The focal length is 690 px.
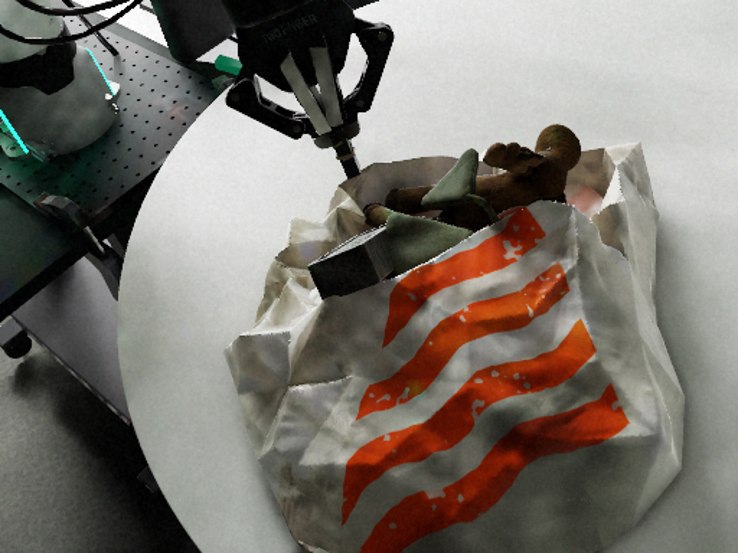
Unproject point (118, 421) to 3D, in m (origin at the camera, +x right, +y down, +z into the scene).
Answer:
(-0.662, 0.383, 1.826)

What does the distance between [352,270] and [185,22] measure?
2.186ft

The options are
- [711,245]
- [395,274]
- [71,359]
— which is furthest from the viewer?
[71,359]

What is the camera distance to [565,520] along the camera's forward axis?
18.26 inches

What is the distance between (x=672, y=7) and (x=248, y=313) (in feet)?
2.122

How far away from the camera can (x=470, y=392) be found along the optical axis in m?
0.470

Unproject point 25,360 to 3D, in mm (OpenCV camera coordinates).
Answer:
(-989, 243, 1985)

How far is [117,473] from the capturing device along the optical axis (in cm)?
173.4

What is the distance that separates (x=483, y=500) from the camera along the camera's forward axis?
0.452 metres

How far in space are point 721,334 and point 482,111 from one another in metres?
0.351

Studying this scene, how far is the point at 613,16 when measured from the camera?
856 mm

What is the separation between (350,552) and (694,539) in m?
0.235

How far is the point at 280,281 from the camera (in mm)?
598

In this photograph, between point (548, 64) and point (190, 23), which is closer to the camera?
point (548, 64)

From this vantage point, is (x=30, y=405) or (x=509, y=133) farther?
(x=30, y=405)

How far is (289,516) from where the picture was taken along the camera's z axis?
0.500 m

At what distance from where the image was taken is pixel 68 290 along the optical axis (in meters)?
1.851

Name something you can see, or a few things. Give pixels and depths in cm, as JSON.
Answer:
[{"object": "dark grey rectangular block", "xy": [352, 271], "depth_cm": 50.6}]
